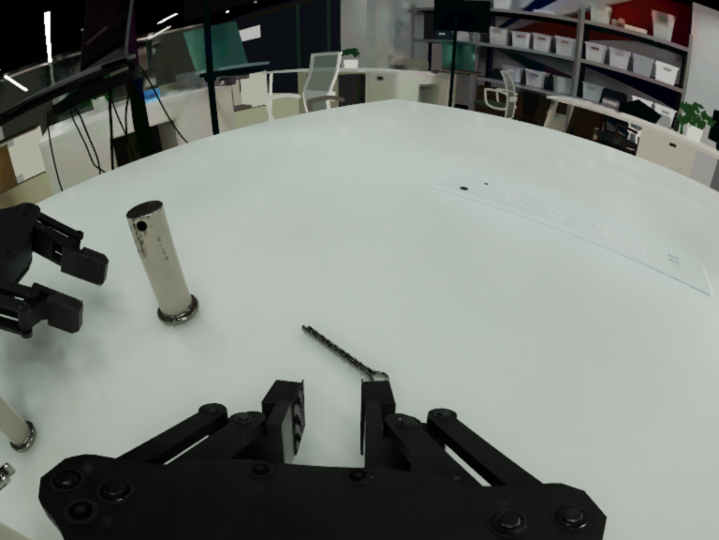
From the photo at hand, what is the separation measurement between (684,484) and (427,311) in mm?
161

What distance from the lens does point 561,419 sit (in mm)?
122

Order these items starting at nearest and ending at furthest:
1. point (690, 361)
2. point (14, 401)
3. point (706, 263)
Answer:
point (14, 401), point (690, 361), point (706, 263)

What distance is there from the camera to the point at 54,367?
0.135m

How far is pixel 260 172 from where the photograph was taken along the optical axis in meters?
0.371

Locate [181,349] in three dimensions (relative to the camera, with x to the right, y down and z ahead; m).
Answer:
(-0.090, 0.040, 0.156)

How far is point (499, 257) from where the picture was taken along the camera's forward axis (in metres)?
0.227

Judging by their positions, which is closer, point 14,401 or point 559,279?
point 14,401

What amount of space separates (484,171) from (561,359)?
288mm

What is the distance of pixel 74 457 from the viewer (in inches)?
1.62

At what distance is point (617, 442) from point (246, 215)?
0.967 ft

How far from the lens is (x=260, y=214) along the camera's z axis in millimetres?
281

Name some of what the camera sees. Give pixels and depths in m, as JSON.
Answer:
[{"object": "thick silver metal pin", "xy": [160, 260], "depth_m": 0.150}, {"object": "clear flat strip", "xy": [637, 246], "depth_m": 0.239}, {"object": "cotter pin", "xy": [341, 355], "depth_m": 0.153}, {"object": "thin silver metal pin", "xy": [15, 429], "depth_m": 0.088}]

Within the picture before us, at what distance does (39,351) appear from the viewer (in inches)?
5.62

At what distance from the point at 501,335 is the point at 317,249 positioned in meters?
0.130

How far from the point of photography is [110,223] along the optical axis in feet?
0.915

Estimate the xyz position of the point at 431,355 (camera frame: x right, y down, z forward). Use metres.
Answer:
(0.033, 0.040, 0.156)

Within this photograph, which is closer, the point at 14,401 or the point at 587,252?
the point at 14,401
